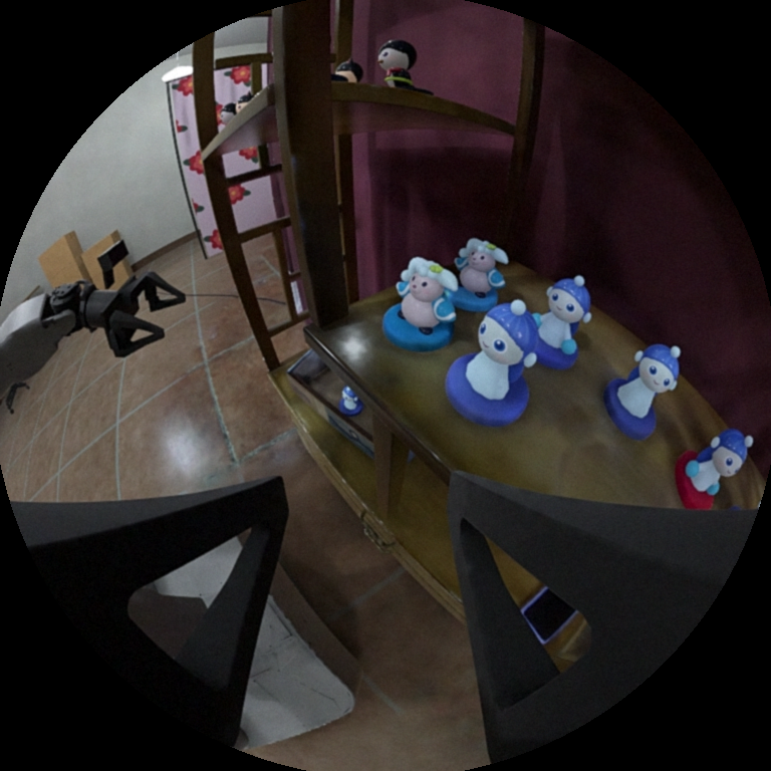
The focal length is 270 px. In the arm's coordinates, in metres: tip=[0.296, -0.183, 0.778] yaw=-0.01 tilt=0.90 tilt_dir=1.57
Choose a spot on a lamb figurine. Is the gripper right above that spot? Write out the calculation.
Lamb figurine: at (426, 329)
Going straight down, the gripper lands at: (384, 565)
Offset right in the picture ≈ 0.029 m
Offset up in the picture ≈ 0.098 m
Picture right, in the arm's axes = (cos(yaw), sin(yaw)) = (cos(-0.01), sin(-0.01)) = (1.000, -0.010)
Picture up, in the arm's axes = (-sin(yaw), cos(yaw)) = (0.010, 1.000)
Move = offset right × picture right + offset up × picture up = 0.029 × (1.000, -0.010) + 0.098 × (0.010, 1.000) = (0.030, 0.098) m
Goal = tip + move = (0.296, -0.183) + (0.030, 0.098) = (0.326, -0.085) m
Length of the move = √(0.030² + 0.098²) = 0.102 m
Lined up (within 0.02 m)? 0.102 ≥ 0.02, so no
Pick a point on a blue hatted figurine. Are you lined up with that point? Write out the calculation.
Blue hatted figurine: at (499, 366)
Going straight down, the gripper lands at: (384, 565)
Offset right in the picture ≈ 0.056 m
Offset up in the picture ≈ 0.057 m
Picture right, in the arm's axes = (cos(yaw), sin(yaw)) = (cos(-0.01), sin(-0.01)) = (1.000, -0.010)
Picture up, in the arm's axes = (-sin(yaw), cos(yaw)) = (0.010, 1.000)
Move = offset right × picture right + offset up × picture up = 0.056 × (1.000, -0.010) + 0.057 × (0.010, 1.000) = (0.057, 0.056) m
Goal = tip + move = (0.296, -0.183) + (0.057, 0.056) = (0.353, -0.127) m
Length of the move = √(0.057² + 0.056²) = 0.080 m
Lined up (within 0.02 m)? 0.080 ≥ 0.02, so no
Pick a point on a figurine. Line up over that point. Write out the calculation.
Figurine: at (396, 80)
Going straight down, the gripper lands at: (384, 565)
Offset right in the picture ≈ 0.013 m
Offset up in the picture ≈ 0.209 m
Picture right, in the arm's axes = (cos(yaw), sin(yaw)) = (cos(-0.01), sin(-0.01)) = (1.000, -0.010)
Picture up, in the arm's axes = (-sin(yaw), cos(yaw)) = (0.010, 1.000)
Move = offset right × picture right + offset up × picture up = 0.013 × (1.000, -0.010) + 0.209 × (0.010, 1.000) = (0.015, 0.209) m
Goal = tip + move = (0.296, -0.183) + (0.015, 0.209) = (0.311, 0.026) m
Length of the move = √(0.015² + 0.209²) = 0.210 m
Lined up already (within 0.02 m)? 0.210 ≥ 0.02, so no
